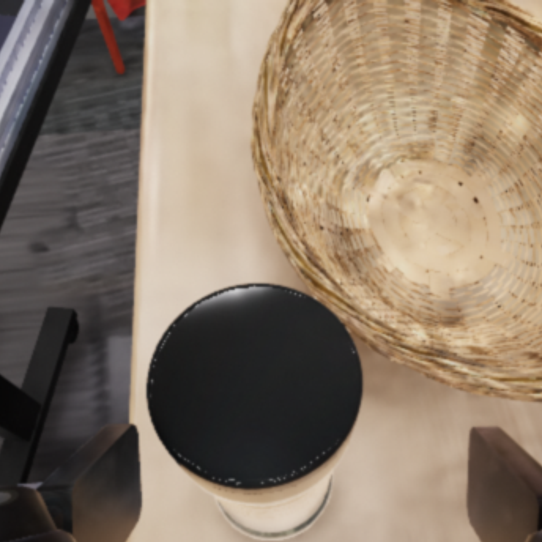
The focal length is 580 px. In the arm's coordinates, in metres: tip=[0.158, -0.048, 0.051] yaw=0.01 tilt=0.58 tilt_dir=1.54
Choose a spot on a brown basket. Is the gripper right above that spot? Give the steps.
Brown basket: pixel (413, 241)
Spot straight below the gripper: (300, 514)
Offset right in the picture: about 0.058 m
Offset up in the picture: about 0.132 m
Picture right, in the arm's axes = (cos(yaw), sin(yaw)) = (cos(0.01), sin(0.01)) = (1.000, 0.010)
Picture up, in the arm's axes = (-sin(yaw), cos(yaw)) = (-0.010, 1.000)
Move = offset right * picture right + offset up * picture up = 0.058 * (1.000, 0.010) + 0.132 * (-0.010, 1.000) = (0.057, 0.133) m
Target = tip + move = (0.158, -0.048) + (0.057, 0.133) = (0.215, 0.085) m
Distance to move = sqrt(0.057^2 + 0.133^2) = 0.145 m
Lined up (within 0.02 m)? 0.145 >= 0.02, so no
